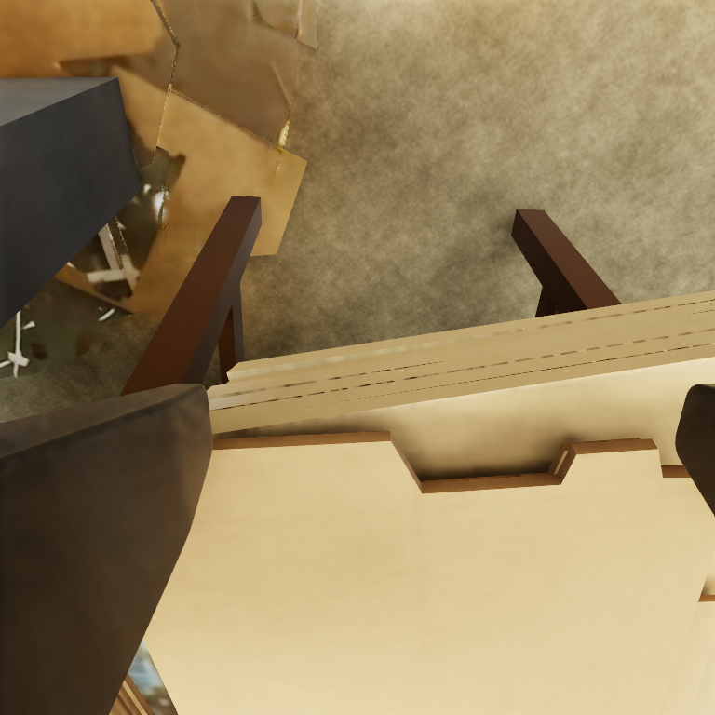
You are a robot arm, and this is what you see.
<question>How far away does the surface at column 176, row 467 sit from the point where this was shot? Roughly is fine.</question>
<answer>7 cm.</answer>
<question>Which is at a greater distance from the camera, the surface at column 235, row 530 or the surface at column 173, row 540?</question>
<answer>The surface at column 235, row 530.</answer>
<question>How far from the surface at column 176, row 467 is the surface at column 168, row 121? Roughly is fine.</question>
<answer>81 cm.</answer>
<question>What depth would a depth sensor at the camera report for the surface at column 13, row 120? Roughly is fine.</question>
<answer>51 cm.</answer>
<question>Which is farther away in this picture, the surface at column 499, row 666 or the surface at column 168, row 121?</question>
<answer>The surface at column 168, row 121.</answer>
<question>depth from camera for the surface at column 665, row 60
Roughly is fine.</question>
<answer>75 cm.</answer>
